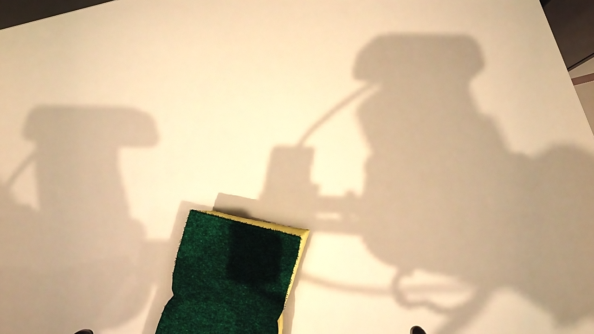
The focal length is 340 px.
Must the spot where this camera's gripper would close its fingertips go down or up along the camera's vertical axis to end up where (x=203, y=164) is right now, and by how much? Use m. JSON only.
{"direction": "up", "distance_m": 0.056}

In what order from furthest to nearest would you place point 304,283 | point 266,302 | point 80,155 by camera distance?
1. point 80,155
2. point 304,283
3. point 266,302

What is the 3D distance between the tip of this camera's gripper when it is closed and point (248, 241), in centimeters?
9.8

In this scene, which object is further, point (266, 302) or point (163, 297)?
point (163, 297)

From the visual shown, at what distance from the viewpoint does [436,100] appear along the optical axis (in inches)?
9.21

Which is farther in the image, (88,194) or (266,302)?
(88,194)

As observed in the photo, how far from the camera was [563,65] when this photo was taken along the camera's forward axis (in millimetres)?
233

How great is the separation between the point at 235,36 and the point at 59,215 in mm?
177

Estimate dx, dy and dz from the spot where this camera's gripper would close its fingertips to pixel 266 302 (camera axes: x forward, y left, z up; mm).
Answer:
(94, 6, -23)

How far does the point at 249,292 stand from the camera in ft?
0.628

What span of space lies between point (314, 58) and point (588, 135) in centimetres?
19.2

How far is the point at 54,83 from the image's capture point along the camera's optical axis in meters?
0.249

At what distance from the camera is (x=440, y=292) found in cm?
21.5

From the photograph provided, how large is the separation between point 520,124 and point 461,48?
0.066 meters

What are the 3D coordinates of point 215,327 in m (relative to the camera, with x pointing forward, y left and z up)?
(0.190, 0.046, -0.090)

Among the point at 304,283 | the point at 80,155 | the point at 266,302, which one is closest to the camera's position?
the point at 266,302

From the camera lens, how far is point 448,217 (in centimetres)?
22.2

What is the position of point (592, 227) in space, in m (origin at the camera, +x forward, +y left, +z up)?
(0.217, -0.190, -0.039)

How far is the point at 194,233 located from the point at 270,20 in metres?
0.161

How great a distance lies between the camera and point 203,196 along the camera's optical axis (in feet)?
0.759

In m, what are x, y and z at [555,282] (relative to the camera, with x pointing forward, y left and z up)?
(0.213, -0.163, -0.073)

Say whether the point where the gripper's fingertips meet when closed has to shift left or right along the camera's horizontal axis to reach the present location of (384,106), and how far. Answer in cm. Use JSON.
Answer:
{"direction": "right", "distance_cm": 7.2}

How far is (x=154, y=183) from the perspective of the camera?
23.4cm

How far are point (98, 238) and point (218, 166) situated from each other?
0.095 meters

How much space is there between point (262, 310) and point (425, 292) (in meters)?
0.104

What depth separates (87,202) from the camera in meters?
0.235

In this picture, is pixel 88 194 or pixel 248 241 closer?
pixel 248 241
